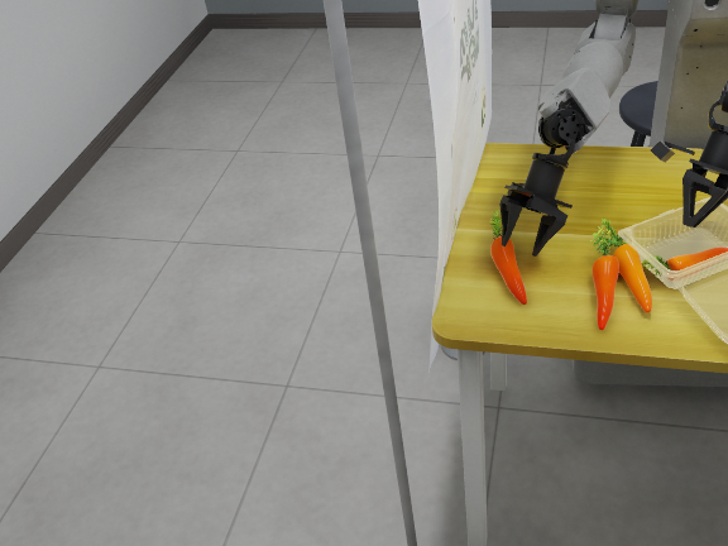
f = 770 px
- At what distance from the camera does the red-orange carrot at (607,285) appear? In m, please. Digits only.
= 1.26
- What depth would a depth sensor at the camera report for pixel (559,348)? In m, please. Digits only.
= 1.22
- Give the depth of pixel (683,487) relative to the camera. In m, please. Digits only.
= 1.82
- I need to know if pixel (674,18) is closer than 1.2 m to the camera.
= no
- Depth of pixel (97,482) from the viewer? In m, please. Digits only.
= 2.04
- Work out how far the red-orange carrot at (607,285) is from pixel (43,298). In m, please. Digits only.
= 2.02
